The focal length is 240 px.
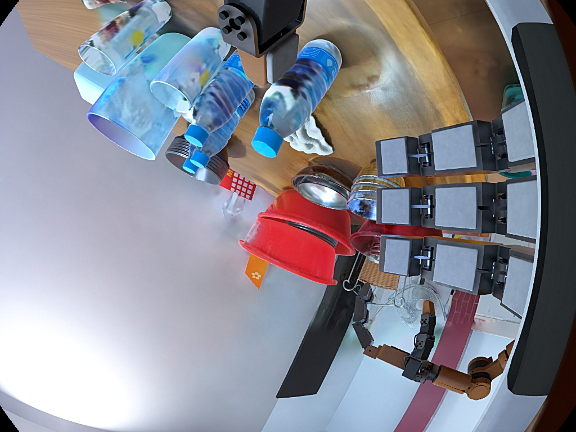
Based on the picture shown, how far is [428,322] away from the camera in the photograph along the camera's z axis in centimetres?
38.3

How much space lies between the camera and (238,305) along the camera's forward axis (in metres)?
1.39

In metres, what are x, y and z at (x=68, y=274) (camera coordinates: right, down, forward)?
(-1.087, 0.292, 0.796)

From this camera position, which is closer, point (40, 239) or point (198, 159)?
point (198, 159)

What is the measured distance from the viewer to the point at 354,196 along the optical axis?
17.64 inches

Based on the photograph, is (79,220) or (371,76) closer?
(371,76)

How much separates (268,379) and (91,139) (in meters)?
1.98

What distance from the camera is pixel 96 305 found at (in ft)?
2.89

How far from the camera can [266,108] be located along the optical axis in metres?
0.23

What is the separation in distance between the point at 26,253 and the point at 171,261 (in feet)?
2.75

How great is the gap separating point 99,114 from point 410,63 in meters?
0.42

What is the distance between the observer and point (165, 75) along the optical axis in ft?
0.79

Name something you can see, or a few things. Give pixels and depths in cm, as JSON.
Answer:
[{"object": "water bottle", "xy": [210, 102], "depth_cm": 27.2}, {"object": "patterned glass", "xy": [143, 18], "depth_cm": 21.0}, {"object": "red basin", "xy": [314, 251], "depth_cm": 74.8}]

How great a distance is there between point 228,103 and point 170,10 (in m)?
0.21

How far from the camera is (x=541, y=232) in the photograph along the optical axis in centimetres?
3.7

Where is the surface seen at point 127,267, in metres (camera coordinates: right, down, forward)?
(-0.812, 0.261, 0.998)

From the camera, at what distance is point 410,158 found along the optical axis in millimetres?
155

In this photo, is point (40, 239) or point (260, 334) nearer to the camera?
point (40, 239)
